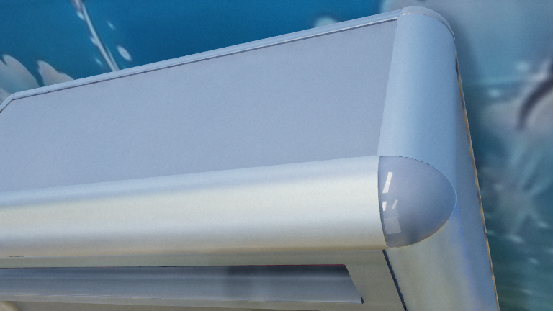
**Question:** Can you measure pixel (392,215) to pixel (457,168) (cm)?
**Answer:** 4.1 cm

**Question:** Estimate, in the real 3D scene, the distance from pixel (290,245) to pixel (68,263). In cm, please.
**Answer:** 8.3 cm

**Question:** Report the depth value at pixel (68,263). In cm, please.
**Answer:** 16.4 cm

**Question:** What's the front-to-back distance from pixel (300,80) to pixel (471,36), relative to the camera (cm)?
**Answer:** 3.1 cm

